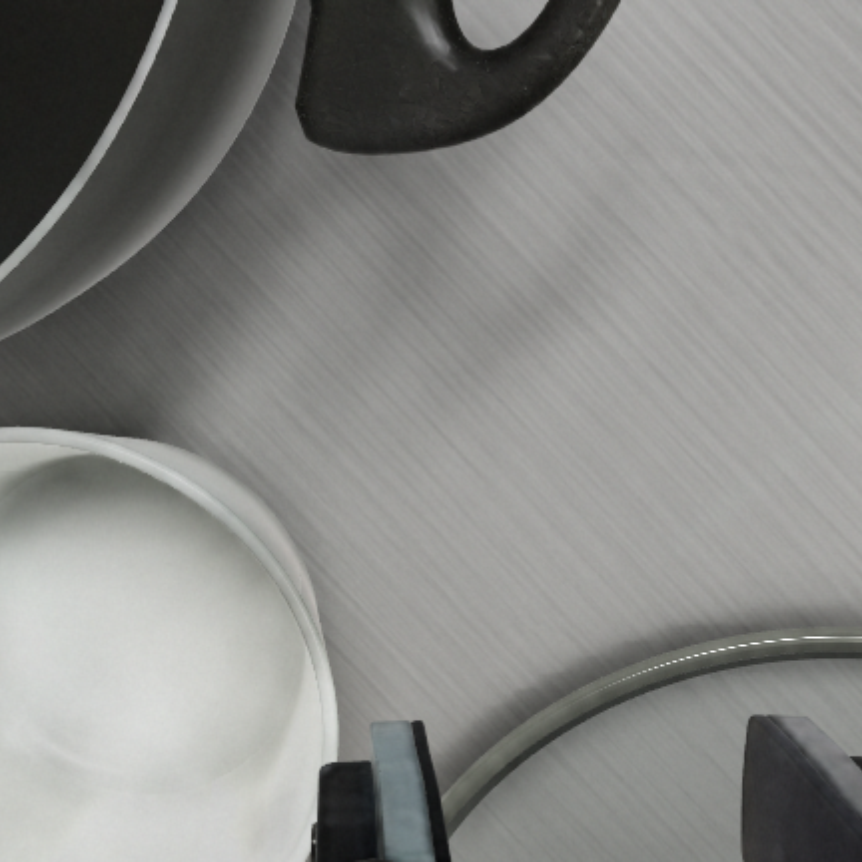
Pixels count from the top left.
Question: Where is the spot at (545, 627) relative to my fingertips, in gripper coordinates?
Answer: 0.025 meters right, 0.035 meters down and 0.157 meters forward.

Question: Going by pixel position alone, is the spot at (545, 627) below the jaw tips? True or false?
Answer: False.

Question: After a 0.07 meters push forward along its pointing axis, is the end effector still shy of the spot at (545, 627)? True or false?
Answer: True.

